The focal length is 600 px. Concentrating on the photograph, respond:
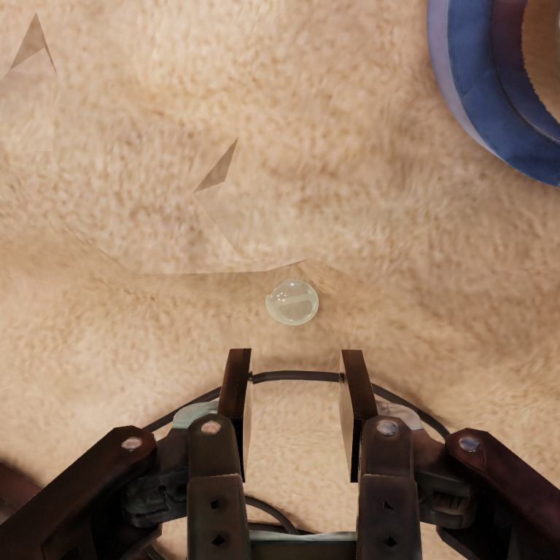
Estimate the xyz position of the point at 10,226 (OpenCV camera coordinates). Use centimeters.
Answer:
(-9.2, -1.8, 20.5)

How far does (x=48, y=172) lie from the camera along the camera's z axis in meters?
0.190

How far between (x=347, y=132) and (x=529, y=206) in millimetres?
72

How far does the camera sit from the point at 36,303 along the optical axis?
0.232 m

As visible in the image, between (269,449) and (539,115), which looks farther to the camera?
(269,449)

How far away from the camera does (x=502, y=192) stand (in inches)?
8.51

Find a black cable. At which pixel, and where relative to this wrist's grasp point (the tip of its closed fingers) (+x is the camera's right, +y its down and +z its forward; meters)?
[270,376], offset (-0.008, 0.006, 0.035)

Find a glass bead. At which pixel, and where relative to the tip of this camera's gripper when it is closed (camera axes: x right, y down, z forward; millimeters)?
(287, 308), offset (-2, -20, 29)

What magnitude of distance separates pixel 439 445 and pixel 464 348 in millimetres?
79

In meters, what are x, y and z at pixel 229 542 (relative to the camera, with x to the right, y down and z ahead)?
(-0.009, 0.048, 0.109)

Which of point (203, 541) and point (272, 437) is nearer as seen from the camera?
point (203, 541)

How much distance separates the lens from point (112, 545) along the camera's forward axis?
14.2cm

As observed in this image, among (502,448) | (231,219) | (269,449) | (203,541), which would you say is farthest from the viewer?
(269,449)

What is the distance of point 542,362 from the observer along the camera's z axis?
0.722 ft

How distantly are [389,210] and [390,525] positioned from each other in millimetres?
123

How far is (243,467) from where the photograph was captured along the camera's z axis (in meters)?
0.160

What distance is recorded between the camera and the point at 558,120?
0.143 m

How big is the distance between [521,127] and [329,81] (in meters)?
0.062

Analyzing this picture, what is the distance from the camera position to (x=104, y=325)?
23.8 centimetres
